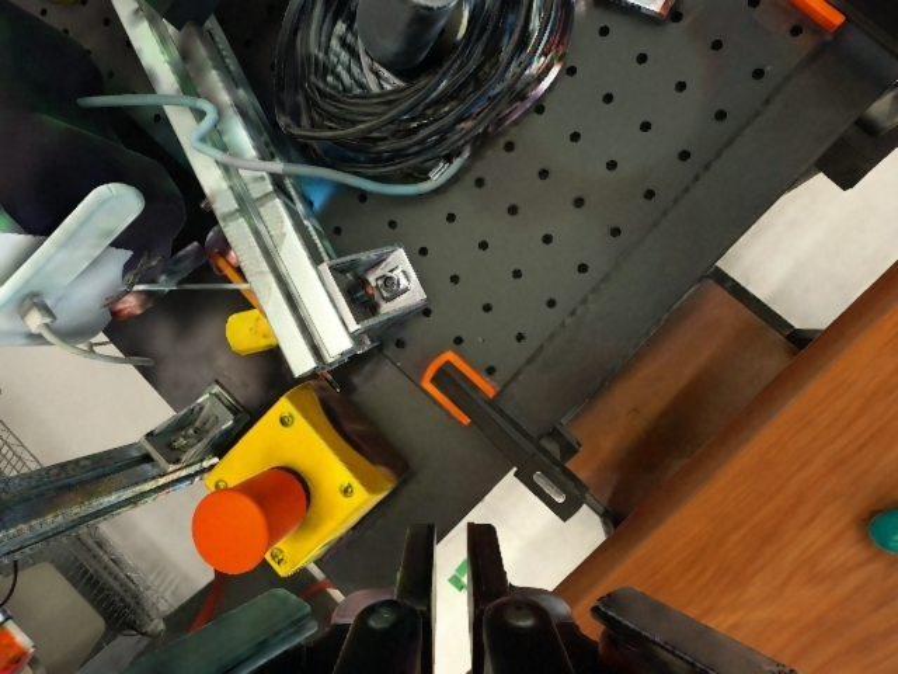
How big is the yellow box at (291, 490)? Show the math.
Actual size: about 10.8 cm
Edges: (216, 569), (364, 415)
Size in the image = sqrt((364 - 216)^2 + (569 - 415)^2) = 214 px
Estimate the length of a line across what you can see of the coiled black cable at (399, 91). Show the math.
Actual size: about 14.1 cm
Edges: (273, 91), (543, 91)
Size in the image = 543 - 273 = 270 px
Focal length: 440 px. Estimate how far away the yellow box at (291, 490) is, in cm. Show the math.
Distance = focal length * actual size / size in the image = 440 * 10.8 / 214 = 22.2 cm
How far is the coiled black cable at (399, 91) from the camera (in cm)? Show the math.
Distance = focal length * actual size / size in the image = 440 * 14.1 / 270 = 23.0 cm
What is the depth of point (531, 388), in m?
0.262
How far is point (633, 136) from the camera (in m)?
0.236
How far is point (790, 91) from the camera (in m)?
0.231
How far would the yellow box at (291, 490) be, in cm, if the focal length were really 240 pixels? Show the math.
Distance = focal length * actual size / size in the image = 240 * 10.8 / 214 = 12.1 cm
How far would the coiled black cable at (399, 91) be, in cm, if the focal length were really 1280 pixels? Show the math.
Distance = focal length * actual size / size in the image = 1280 * 14.1 / 270 = 66.8 cm
